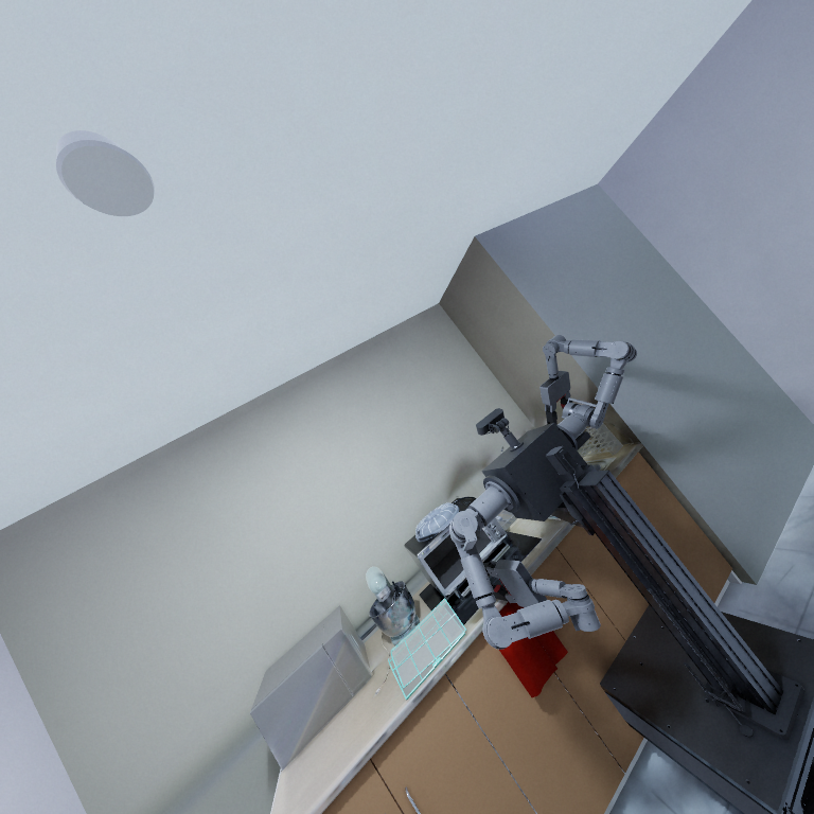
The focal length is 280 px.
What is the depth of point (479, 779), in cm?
103.4
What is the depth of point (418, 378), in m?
2.136
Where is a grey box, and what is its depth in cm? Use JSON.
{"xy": [277, 707], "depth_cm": 117.2}
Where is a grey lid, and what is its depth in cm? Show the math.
Location: (440, 518)
Edges: (415, 536), (457, 505)
Apparent span = √((457 − 415)² + (536 − 505)²) = 52 px
Actual span ≈ 29.1 cm
Distance = focal length × actual span / apparent span = 280 × 29.1 / 52 = 156.7 cm
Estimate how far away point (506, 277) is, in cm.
174.4
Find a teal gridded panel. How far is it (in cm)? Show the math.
Location: (410, 659)
Edges: (411, 630), (437, 657)
Apparent span = √((437 − 411)² + (657 − 630)²) = 37 px
Actual span ≈ 15.6 cm
Distance = focal length × actual span / apparent span = 280 × 15.6 / 37 = 118.1 cm
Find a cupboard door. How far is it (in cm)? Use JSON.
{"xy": [449, 745], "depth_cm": 104.3}
